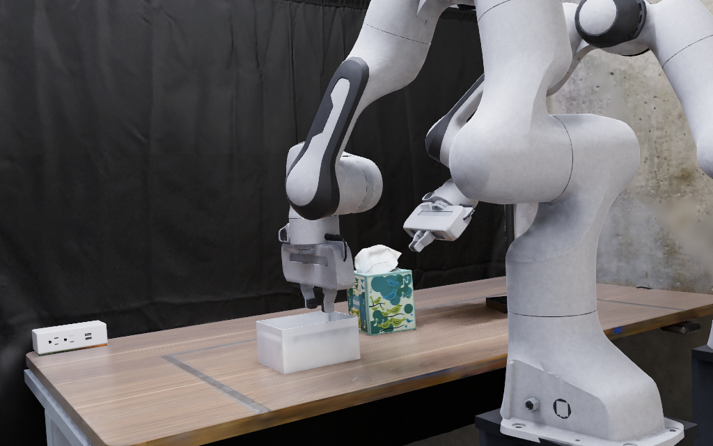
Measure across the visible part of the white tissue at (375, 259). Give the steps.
Physical span ~ 9.4 cm
Endpoints: (355, 259), (396, 259)
Span in pixels = 396 - 355 = 41 px
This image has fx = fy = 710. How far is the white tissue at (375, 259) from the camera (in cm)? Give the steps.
Depth = focal length * physical span / span in pixels = 710 * 9.4 / 41 = 162.8 cm
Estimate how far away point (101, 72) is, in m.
1.60
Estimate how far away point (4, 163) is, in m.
1.49
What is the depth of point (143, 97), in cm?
164.7
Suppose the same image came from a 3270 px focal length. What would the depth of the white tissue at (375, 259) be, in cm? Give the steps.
Depth = focal length * physical span / span in pixels = 3270 * 9.4 / 41 = 749.7 cm
